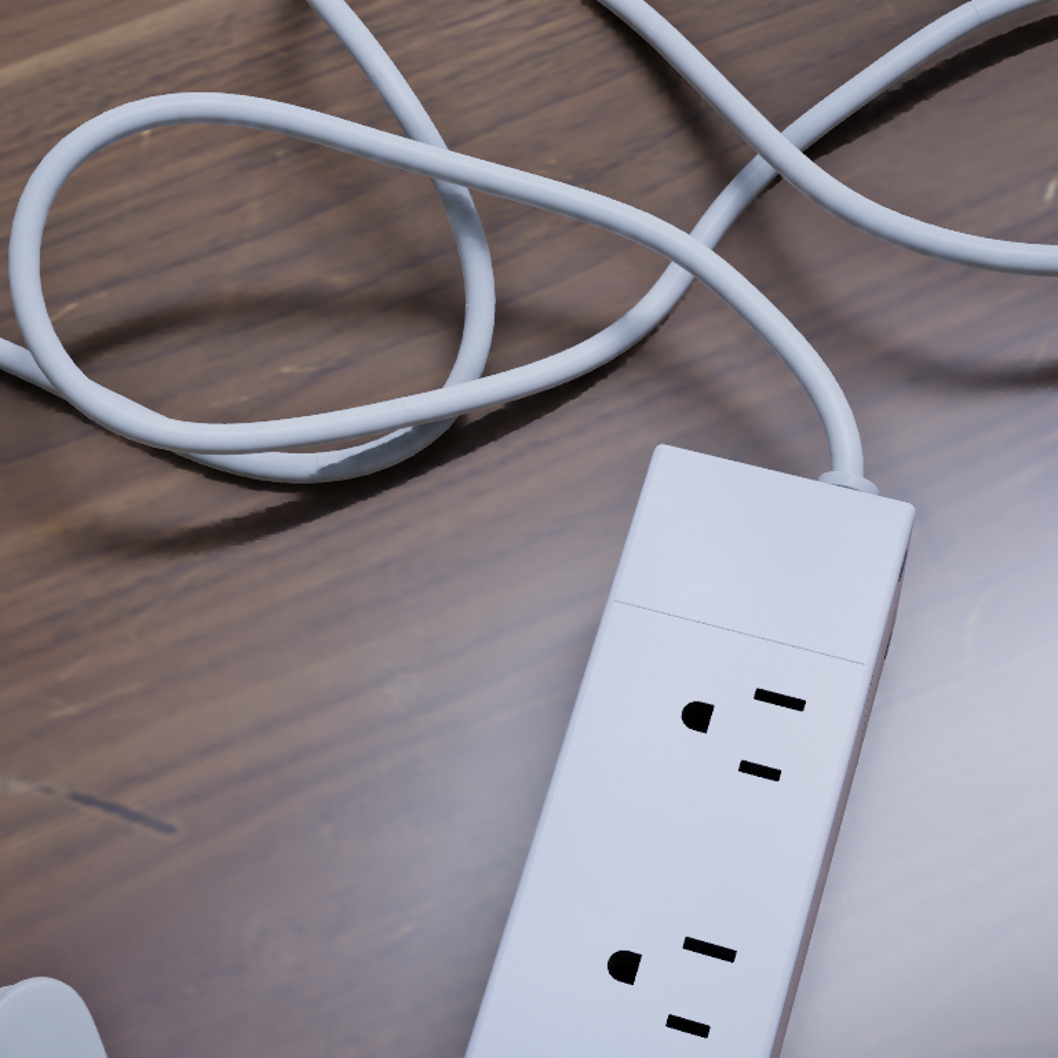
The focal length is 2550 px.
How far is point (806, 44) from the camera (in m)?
0.53
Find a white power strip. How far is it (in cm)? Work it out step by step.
Position in the image: (723, 721)
Endpoints: (563, 740), (844, 815)
Span in pixels = √((844 - 563)² + (815 - 740)²) = 291 px
Real span ≈ 4.7 cm
Depth = focal length · real span / span in pixels = 2550 · 4.7 / 291 = 41.2 cm
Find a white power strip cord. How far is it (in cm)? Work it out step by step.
Position in the image: (248, 456)
Endpoints: (378, 43), (382, 469)
Span in pixels = √((382 - 378)² + (469 - 43)²) = 426 px
Real span ≈ 8.2 cm
Depth = focal length · real span / span in pixels = 2550 · 8.2 / 426 = 49.1 cm
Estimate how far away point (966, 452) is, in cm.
48.7
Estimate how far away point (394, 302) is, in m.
0.51
